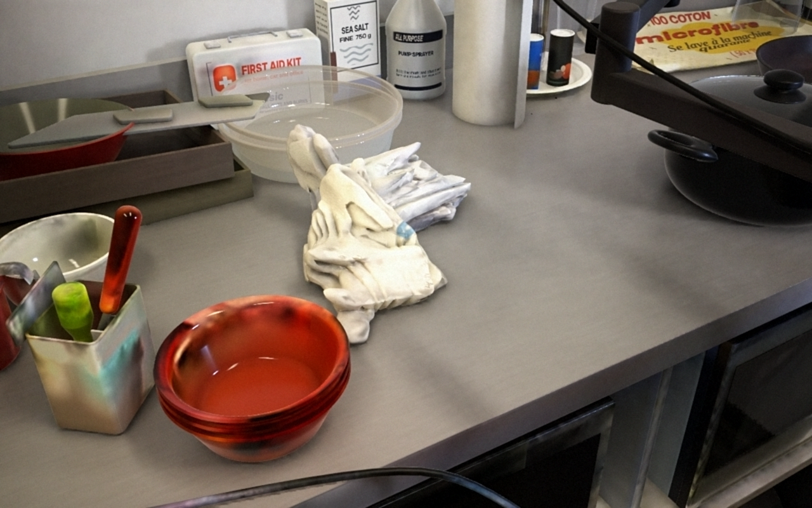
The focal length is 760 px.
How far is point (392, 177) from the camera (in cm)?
87.5
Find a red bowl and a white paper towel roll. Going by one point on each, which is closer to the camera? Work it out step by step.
Red bowl: at (254, 351), depth ≈ 68.4 cm
White paper towel roll: at (477, 42), depth ≈ 112.6 cm
Comparison: 68.4 < 112.6
Answer: red bowl
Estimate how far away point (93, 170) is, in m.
0.858
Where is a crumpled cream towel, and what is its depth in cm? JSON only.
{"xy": [342, 256], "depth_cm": 77.8}
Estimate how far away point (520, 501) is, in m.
0.822
